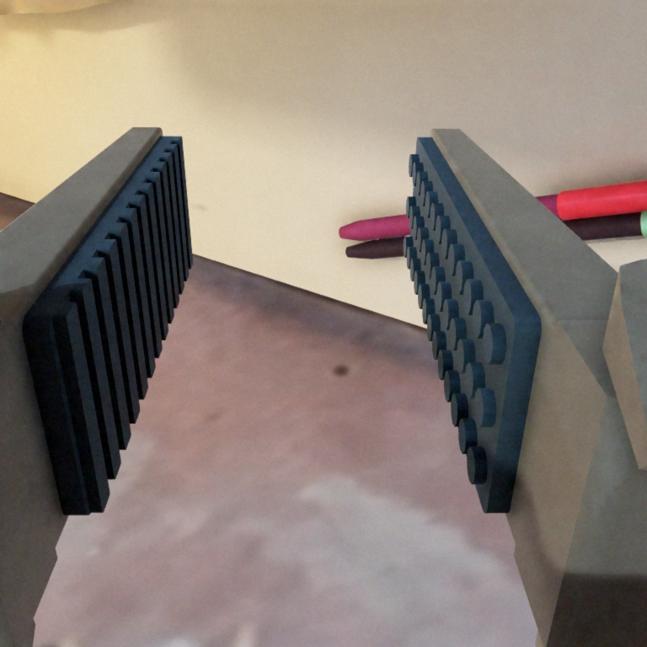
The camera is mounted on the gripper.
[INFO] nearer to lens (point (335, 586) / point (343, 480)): point (335, 586)
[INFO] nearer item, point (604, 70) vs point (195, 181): point (604, 70)
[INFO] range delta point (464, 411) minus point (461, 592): -148 millimetres
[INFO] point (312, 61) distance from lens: 279 millimetres
